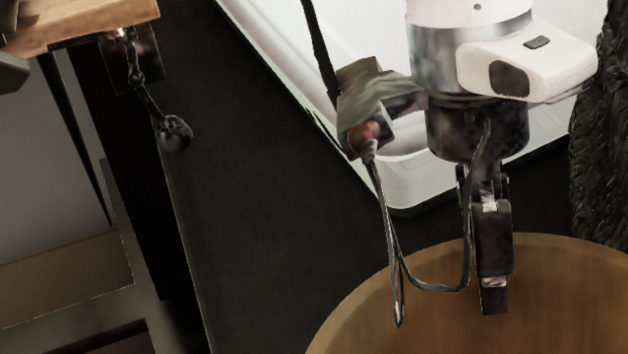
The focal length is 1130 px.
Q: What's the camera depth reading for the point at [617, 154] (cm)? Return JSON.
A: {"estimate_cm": 94.6}
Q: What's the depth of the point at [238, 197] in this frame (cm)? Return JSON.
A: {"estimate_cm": 116.1}
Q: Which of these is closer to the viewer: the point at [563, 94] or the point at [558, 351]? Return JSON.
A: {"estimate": "point at [558, 351]"}
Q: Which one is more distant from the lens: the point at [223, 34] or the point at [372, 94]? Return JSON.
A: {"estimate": "point at [223, 34]"}
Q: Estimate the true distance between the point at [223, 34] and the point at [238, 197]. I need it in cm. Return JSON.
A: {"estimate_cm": 28.7}
